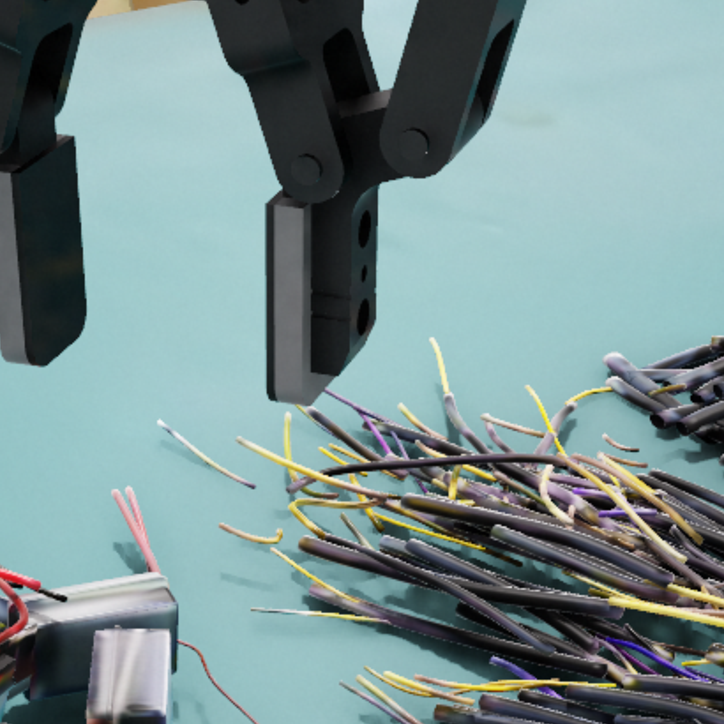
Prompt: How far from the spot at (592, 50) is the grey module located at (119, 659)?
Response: 74.7 cm

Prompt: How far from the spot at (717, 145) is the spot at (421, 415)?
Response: 35.7 cm

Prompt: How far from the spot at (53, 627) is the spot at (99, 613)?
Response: 1.4 cm

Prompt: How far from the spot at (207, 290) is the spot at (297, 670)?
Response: 30.7 cm

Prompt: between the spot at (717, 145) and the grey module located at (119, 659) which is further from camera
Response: I'd go with the spot at (717, 145).

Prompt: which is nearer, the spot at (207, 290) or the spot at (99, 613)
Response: The nearer one is the spot at (99, 613).

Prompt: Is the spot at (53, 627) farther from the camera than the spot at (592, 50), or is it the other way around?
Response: The spot at (592, 50) is further.

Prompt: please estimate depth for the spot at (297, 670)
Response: 66.6 cm from the camera.

